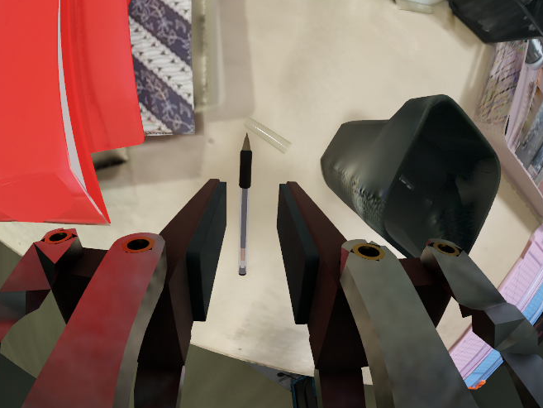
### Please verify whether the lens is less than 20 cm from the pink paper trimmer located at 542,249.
No

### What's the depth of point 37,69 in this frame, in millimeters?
Around 119 mm.

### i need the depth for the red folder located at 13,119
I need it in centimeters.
It's 13.3 cm away.

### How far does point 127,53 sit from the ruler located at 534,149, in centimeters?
About 47.2 cm.

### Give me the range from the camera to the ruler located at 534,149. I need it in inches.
Its depth is about 9.4 in.

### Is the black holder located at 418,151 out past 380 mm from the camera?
No

